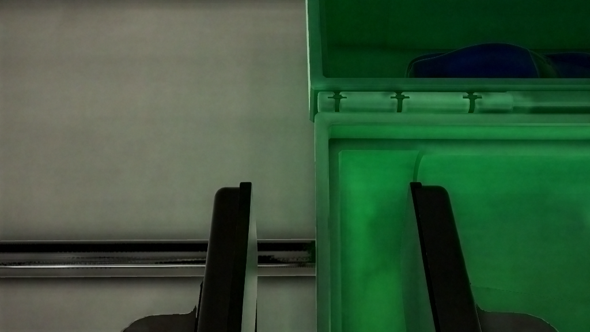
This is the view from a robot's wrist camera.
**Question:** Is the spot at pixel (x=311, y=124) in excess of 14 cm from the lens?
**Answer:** yep

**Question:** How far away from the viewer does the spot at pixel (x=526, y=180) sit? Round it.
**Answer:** approx. 16 cm

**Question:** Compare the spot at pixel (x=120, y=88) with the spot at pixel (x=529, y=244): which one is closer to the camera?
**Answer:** the spot at pixel (x=529, y=244)

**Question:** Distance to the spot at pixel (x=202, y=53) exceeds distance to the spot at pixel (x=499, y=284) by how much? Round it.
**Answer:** approx. 7 cm

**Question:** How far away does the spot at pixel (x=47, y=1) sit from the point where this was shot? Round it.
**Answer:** approx. 25 cm

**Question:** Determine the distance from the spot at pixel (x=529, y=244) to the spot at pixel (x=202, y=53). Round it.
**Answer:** approx. 13 cm

